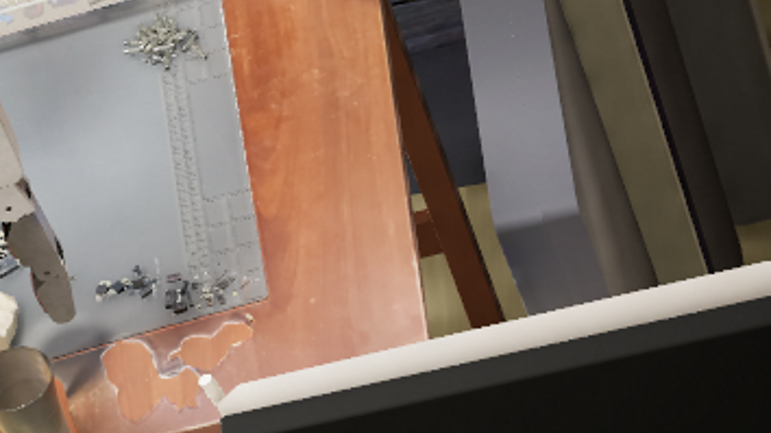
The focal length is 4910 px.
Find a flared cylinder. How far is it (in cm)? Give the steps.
Position in the image: (27, 425)
Endpoints: (2, 430), (58, 392)
Apparent size = √((58 - 2)² + (430 - 392)²) = 68 px
Physical size ≈ 5.6 cm
Depth = focal length × physical size / apparent size = 4910 × 5.6 / 68 = 404.4 cm
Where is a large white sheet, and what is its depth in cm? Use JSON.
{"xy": [279, 388], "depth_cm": 370.5}
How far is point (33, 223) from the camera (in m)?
3.855
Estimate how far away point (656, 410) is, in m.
3.677
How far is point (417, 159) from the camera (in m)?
4.802
